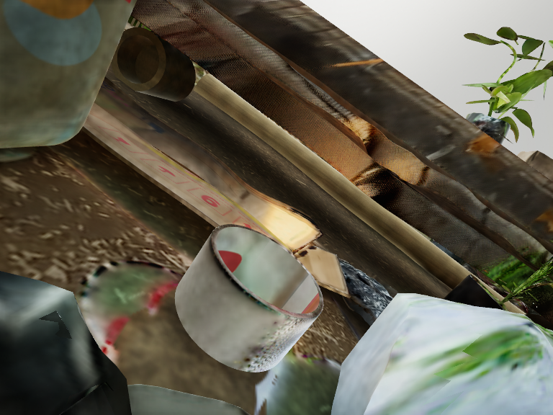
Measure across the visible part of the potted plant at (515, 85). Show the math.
Actual size ~ 16.9 cm
Edge pixels: (462, 84), (546, 86)
Size in the image = sqrt((546 - 462)**2 + (86 - 84)**2) = 84 px
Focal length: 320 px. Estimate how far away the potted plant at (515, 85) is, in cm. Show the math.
Distance from the camera = focal length * actual size / size in the image = 320 * 16.9 / 84 = 64.4 cm
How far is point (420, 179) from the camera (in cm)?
48.9
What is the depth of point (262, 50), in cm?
48.7
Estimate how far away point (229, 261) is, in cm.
23.4
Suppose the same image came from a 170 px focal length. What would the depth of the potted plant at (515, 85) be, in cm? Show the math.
Distance from the camera = focal length * actual size / size in the image = 170 * 16.9 / 84 = 34.2 cm
